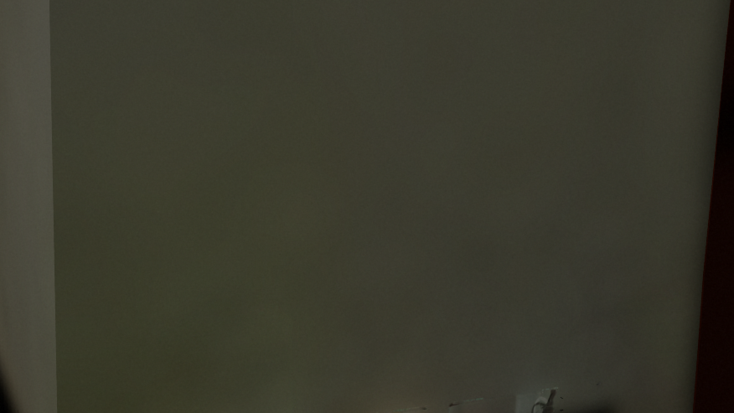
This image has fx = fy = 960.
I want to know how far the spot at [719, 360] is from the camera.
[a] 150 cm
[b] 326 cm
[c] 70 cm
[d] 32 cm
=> b
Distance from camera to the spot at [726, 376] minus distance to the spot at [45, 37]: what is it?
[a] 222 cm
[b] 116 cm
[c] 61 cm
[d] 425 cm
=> b
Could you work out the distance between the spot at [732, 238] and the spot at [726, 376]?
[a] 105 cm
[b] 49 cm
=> b
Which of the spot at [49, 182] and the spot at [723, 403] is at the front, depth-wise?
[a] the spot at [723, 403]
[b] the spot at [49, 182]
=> b
